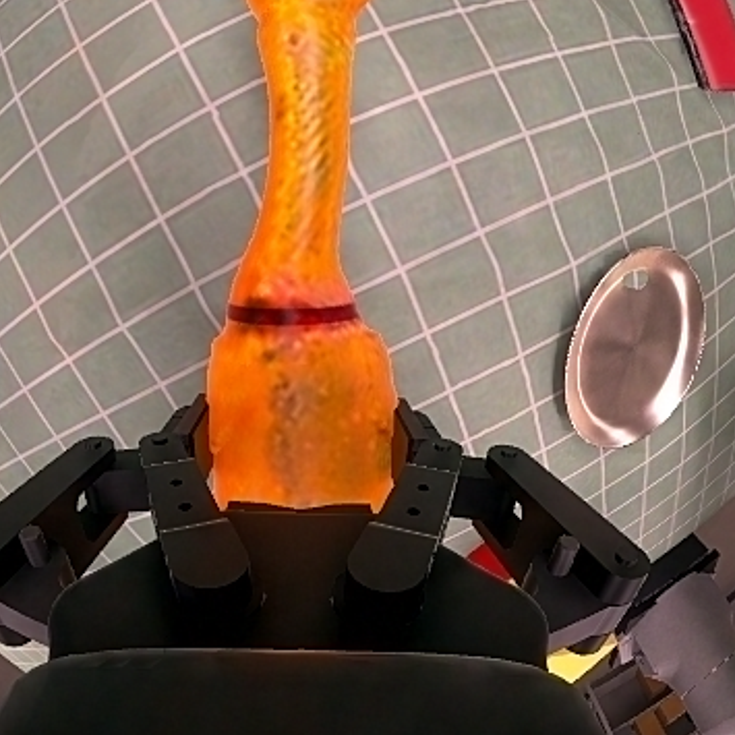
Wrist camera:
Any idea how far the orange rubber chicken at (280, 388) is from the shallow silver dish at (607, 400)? The shallow silver dish at (607, 400) lies at a distance from the orange rubber chicken at (280, 388) of about 23.8 cm.
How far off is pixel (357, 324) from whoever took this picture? From the look of it, pixel (357, 324) is 12.9 cm from the camera.
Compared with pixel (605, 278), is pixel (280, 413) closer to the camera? yes
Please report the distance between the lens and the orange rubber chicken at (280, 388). The estimated depth of the orange rubber chicken at (280, 388) from the camera is 11.5 cm.
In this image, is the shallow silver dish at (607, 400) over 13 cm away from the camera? yes
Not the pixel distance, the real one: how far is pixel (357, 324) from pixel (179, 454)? A string stretched from pixel (357, 324) to pixel (179, 454) would measure 6.7 cm.
